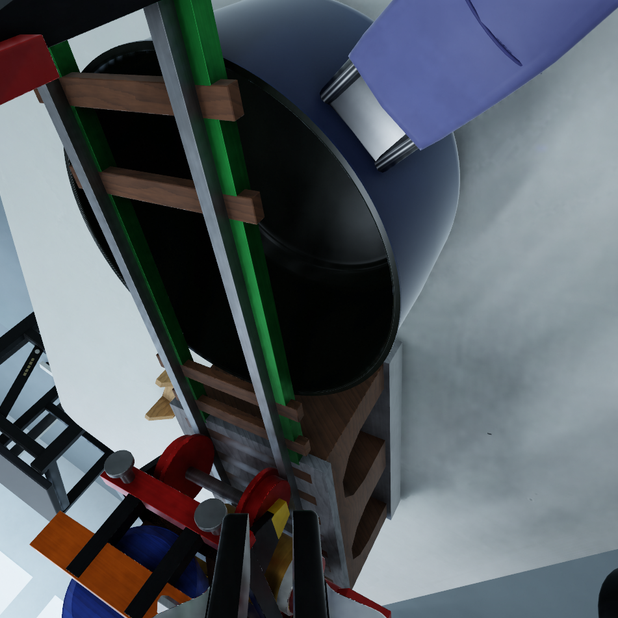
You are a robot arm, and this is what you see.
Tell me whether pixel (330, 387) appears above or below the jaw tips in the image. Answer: In the image, pixel (330, 387) is above the jaw tips.
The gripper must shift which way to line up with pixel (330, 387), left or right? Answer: Right, as far as I can tell.
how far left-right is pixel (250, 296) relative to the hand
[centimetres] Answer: 1.0 cm left, approximately.
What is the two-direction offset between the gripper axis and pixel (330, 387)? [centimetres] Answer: Move the gripper 2.5 cm right and 1.3 cm down.
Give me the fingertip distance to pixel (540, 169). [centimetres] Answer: I estimate 18.9 cm.
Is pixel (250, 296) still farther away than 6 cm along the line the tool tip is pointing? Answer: yes
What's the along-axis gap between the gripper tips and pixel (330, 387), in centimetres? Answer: 11.2 cm ahead.
